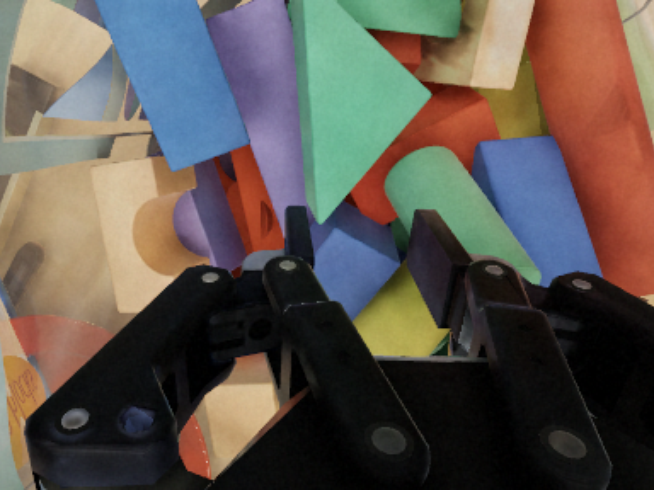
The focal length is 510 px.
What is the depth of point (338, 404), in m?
0.078
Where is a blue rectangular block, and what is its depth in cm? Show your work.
Pixel: (189, 102)
Opposite edges: (133, 87), (217, 54)
Span in the image = sqrt((217 - 133)^2 + (87 - 54)^2) = 90 px
Real span ≈ 3.6 cm
Distance = focal length * real span / span in the image = 510 * 3.6 / 90 = 20.4 cm
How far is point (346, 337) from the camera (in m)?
0.092
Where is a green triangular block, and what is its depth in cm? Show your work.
Pixel: (353, 68)
Opposite edges: (299, 112), (425, 102)
Span in the image = sqrt((425 - 299)^2 + (112 - 102)^2) = 126 px
Real span ≈ 5.5 cm
Distance = focal length * real span / span in the image = 510 * 5.5 / 126 = 22.3 cm
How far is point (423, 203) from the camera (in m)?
0.222
